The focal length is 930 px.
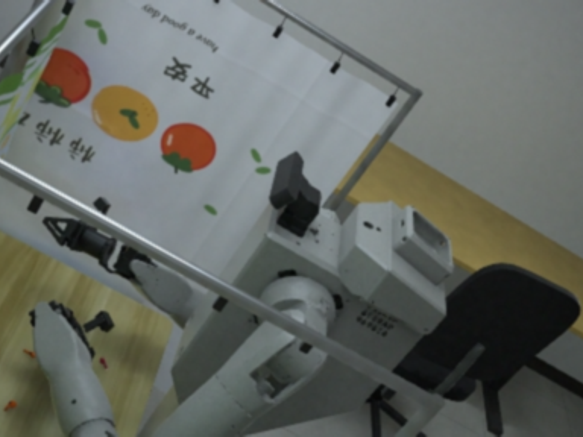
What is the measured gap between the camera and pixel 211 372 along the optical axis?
1965 millimetres

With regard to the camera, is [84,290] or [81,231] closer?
[81,231]

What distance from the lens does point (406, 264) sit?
1804mm

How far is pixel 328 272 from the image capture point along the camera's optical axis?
1.810 metres

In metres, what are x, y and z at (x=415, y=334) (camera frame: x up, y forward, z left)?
(-0.234, 1.865, -0.249)

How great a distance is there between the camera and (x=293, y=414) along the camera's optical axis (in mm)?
2003

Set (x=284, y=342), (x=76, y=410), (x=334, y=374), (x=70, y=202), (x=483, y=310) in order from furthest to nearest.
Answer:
(x=483, y=310), (x=334, y=374), (x=76, y=410), (x=284, y=342), (x=70, y=202)

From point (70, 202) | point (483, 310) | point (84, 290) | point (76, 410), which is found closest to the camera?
point (70, 202)

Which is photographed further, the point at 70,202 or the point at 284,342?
the point at 284,342

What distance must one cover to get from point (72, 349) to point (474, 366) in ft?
6.546

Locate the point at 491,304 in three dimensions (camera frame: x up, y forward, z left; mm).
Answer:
(-303, 3269, -706)

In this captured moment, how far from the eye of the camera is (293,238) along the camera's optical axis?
1809 millimetres

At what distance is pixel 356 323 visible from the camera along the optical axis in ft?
6.120

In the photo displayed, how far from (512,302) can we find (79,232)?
173.0cm

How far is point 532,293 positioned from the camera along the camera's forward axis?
3226 mm

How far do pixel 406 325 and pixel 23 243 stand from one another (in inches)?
44.98

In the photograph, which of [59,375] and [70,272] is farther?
[70,272]

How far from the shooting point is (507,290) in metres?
3.219

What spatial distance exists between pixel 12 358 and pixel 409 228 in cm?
99.4

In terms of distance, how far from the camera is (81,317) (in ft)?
7.826

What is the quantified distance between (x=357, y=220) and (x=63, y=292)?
0.937 metres

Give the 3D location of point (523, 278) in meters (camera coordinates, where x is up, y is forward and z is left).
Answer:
(-0.206, 3.175, -0.796)

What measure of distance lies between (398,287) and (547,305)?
167.2 centimetres
